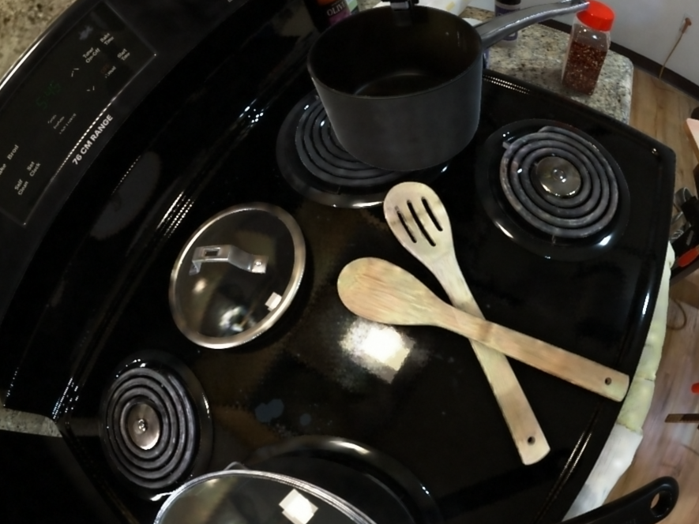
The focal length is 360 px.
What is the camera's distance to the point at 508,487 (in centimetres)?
24.9

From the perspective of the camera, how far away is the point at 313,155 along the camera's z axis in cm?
41.3

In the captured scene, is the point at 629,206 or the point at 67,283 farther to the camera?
the point at 67,283

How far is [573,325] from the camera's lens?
28.8cm

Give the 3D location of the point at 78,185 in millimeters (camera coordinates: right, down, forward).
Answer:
(-334, -96, 349)

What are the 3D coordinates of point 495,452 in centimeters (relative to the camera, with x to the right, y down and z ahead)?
(12.8, 16.5, 26.4)

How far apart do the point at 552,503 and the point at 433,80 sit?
0.487 metres

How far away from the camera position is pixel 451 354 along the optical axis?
307mm

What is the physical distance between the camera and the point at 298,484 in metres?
0.194

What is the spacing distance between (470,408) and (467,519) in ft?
0.342

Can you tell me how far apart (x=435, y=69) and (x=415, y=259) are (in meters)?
0.257

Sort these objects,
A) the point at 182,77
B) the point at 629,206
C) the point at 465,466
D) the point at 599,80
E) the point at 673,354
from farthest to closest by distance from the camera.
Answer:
the point at 673,354
the point at 599,80
the point at 182,77
the point at 629,206
the point at 465,466

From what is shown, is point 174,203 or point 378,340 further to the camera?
point 174,203

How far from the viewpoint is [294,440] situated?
30.4 cm

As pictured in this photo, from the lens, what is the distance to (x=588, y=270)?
0.992 feet

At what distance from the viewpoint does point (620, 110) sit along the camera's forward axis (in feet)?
1.376

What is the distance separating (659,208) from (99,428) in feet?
2.399
